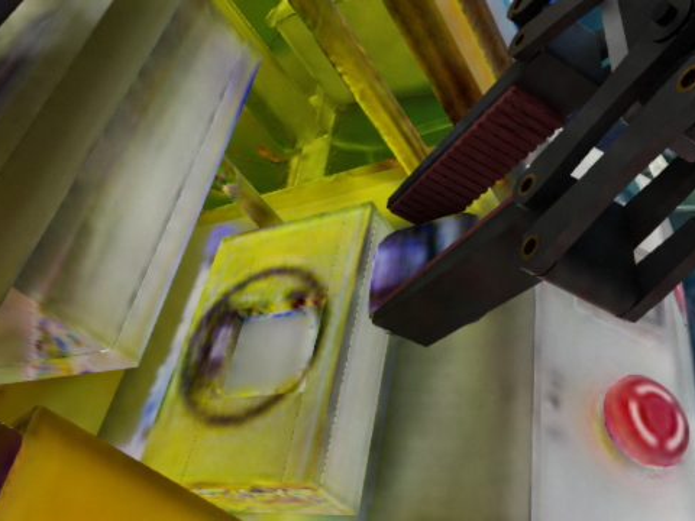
Roughly how far is point [5, 80] from the red stop button at [637, 431] in the actual scene?
~10.4 in

Please tell me the depth of point [73, 297] as seen from the camera.
~7.2 in

I want the one farther from the camera, point [113, 259] or the red stop button at [637, 431].
The red stop button at [637, 431]

Camera-to-point [217, 119] range?
~9.6 in

Depth of point [255, 243] from the viewer?
~14.3 in

Which is closer to the camera if you compare point [5, 80] and point [608, 379]?
Point [5, 80]

